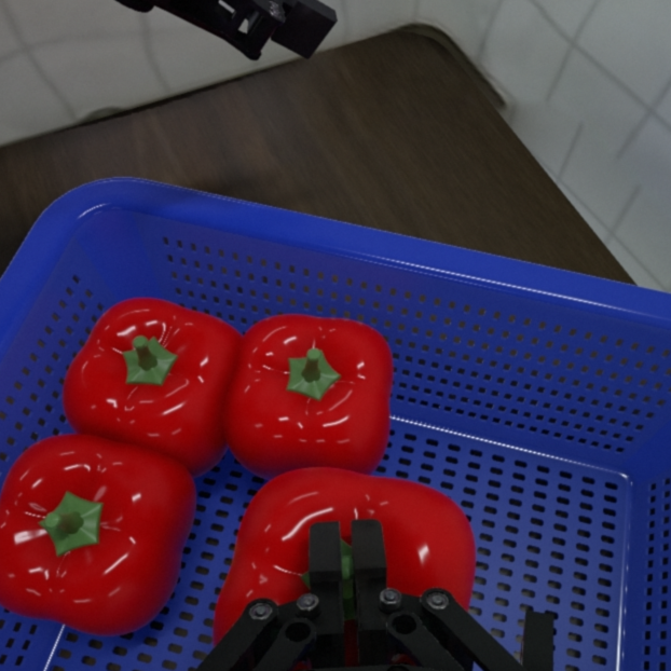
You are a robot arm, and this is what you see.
Q: What's the distance between pixel (328, 411) and the blue plastic basket at (101, 237)? (Unit: centimeters)
A: ~13.9 centimetres.
Q: how far away is the blue plastic basket at (101, 237) from the camera in this shot
(Unit: centimeters)
A: ~30.8 centimetres.
Q: Does the red pepper at (285, 375) sit beyond the 21 centimetres mark from the camera? True or false?
A: True.
Q: What's the camera's distance to pixel (235, 533)? (Unit: centimeters)
A: ~33.5 centimetres.
Q: In this picture, how far from the camera is pixel (347, 530)? (Unit: centimeters)
A: ~17.9 centimetres.
Q: I'd like the distance from the camera to pixel (78, 444). (Unit: centimeters)
A: ~25.5 centimetres.
Q: Can you measure the red pepper at (285, 375) to pixel (292, 97)? (Unit: centimeters)
A: ~29.5 centimetres.
